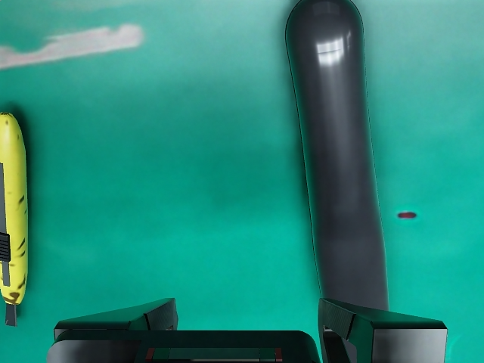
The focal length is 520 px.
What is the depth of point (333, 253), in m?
0.261
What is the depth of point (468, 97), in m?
0.229
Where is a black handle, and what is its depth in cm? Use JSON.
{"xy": [325, 97], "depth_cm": 21.2}
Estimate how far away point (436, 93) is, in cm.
22.8
